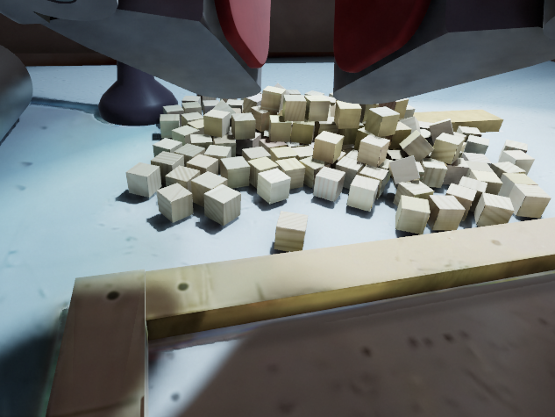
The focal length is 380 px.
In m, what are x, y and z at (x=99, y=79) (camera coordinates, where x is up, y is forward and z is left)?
(0.101, 0.288, 0.139)

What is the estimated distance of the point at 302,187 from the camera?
170mm

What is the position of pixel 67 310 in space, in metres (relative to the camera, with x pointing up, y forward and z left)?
(-0.029, 0.103, 0.059)

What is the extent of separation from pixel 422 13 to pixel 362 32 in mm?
16

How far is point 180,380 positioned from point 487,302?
0.307 ft

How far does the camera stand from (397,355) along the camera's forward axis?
10.0 cm

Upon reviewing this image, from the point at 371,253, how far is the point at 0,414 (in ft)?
0.343

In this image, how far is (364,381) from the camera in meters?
0.093

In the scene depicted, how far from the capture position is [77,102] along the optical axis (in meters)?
0.243

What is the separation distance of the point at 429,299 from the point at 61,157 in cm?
17.0

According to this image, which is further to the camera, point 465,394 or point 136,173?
point 136,173

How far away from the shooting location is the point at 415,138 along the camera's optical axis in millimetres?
174

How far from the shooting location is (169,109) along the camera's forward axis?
0.212 metres

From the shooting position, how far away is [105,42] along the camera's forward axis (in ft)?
0.220

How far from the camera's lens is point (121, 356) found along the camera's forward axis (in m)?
0.084

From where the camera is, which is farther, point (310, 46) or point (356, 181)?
point (310, 46)

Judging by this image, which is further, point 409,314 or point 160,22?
point 409,314
